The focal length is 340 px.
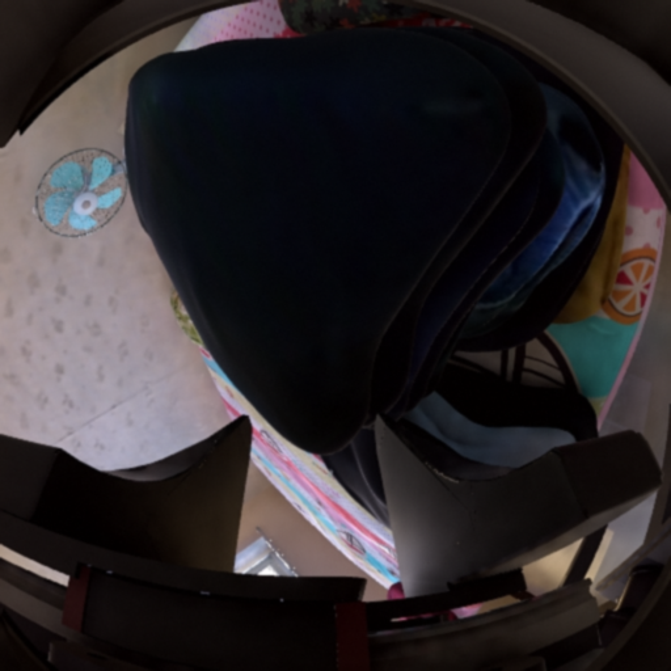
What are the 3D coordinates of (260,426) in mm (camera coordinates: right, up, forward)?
(-308, -372, 1325)

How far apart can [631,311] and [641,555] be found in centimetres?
31.3

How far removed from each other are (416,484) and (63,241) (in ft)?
4.819

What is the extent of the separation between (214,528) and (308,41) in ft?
0.527

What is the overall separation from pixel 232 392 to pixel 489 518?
148.0cm

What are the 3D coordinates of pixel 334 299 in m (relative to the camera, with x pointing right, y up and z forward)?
(0.000, 0.012, 0.109)

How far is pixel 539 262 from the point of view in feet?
0.507

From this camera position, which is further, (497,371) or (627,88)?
(497,371)

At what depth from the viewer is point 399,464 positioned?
10.6 centimetres

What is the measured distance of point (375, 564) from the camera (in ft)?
3.661

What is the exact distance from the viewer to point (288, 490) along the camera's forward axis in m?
1.574

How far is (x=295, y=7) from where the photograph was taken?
0.226 meters

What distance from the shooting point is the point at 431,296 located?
0.139 meters

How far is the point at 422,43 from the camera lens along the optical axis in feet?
0.201

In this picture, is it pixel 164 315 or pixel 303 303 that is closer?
pixel 303 303

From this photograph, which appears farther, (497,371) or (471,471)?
(497,371)

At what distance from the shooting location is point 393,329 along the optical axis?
0.471 feet
